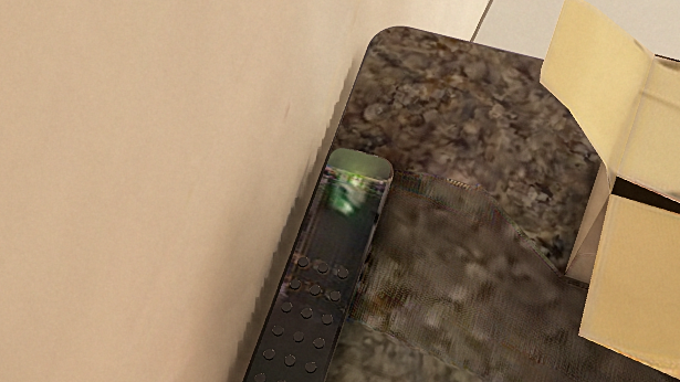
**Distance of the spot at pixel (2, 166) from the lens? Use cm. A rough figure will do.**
20

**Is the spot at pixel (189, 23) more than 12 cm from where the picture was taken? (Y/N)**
Y

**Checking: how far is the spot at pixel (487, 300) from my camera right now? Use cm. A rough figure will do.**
47

